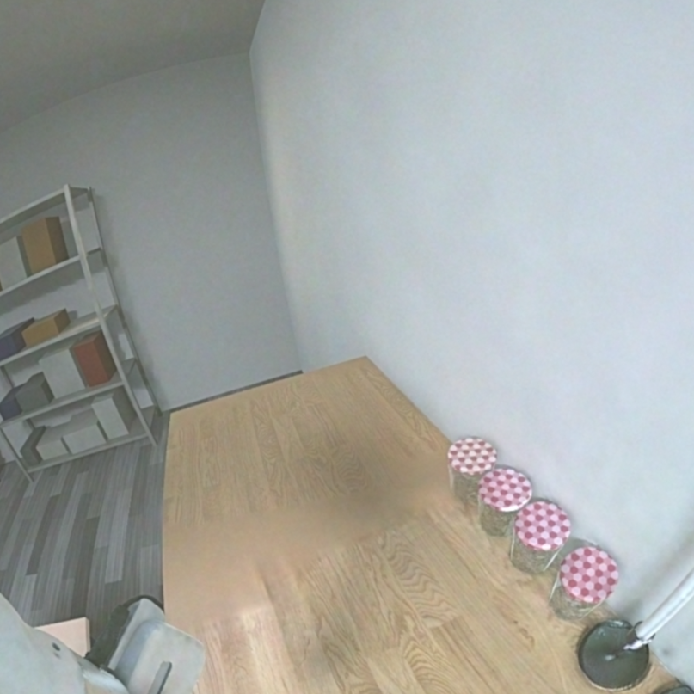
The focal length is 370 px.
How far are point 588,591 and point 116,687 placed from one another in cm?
50.0

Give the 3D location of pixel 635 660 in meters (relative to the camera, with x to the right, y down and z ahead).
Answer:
(0.390, 0.419, 0.253)

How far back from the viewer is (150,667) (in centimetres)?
14.3

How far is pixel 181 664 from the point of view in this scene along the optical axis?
0.17 m

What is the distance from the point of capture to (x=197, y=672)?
179 millimetres

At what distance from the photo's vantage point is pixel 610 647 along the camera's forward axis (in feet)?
0.94

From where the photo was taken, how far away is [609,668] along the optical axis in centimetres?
26.0

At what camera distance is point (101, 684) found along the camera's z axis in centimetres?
10.0

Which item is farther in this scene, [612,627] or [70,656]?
[612,627]

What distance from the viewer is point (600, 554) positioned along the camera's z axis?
0.36m

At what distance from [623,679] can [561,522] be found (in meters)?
0.27

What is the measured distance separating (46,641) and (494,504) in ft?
1.82

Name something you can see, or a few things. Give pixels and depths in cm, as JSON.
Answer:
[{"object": "black candle holder", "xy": [623, 657], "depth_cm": 26.5}]

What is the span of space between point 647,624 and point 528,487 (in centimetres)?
29.6

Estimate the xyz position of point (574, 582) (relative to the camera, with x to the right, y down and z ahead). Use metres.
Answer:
(0.291, 0.298, 0.337)

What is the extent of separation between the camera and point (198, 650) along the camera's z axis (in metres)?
0.19

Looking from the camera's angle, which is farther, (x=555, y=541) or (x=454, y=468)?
(x=454, y=468)

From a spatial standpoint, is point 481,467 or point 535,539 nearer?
point 535,539
